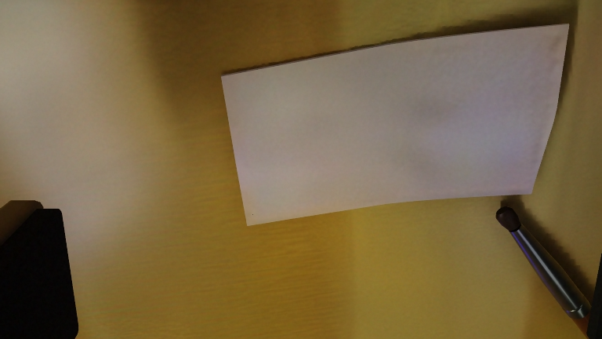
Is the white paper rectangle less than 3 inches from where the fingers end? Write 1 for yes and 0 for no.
1
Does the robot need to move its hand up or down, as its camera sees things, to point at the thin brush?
down
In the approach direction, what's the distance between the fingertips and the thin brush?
approx. 1.5 inches
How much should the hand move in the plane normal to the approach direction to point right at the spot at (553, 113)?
1.7 inches right, 0.5 inches up
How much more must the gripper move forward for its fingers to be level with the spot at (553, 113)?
approx. 0.9 inches
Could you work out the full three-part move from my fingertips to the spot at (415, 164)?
0.7 inches right, 0.0 inches up, 1.2 inches forward
